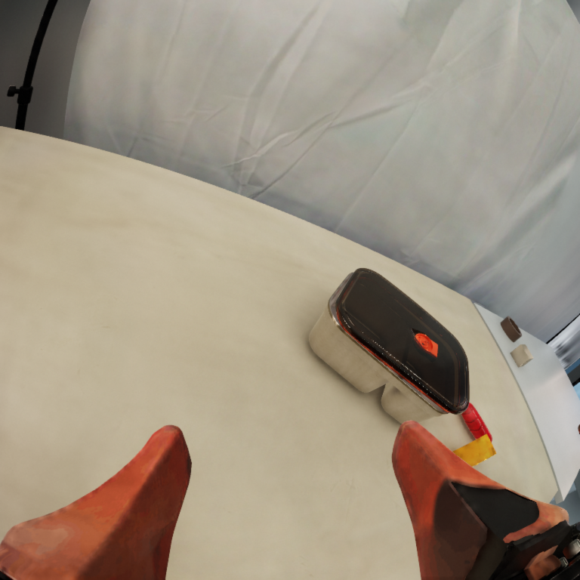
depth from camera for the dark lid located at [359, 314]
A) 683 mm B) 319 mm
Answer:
B
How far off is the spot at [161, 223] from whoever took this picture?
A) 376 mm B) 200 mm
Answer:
A
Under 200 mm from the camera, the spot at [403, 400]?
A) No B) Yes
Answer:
A
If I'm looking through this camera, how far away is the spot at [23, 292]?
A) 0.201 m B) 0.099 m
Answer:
A
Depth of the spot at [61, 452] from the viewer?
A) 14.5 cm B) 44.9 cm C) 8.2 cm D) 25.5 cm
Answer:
A
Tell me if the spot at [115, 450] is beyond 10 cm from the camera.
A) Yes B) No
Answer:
A
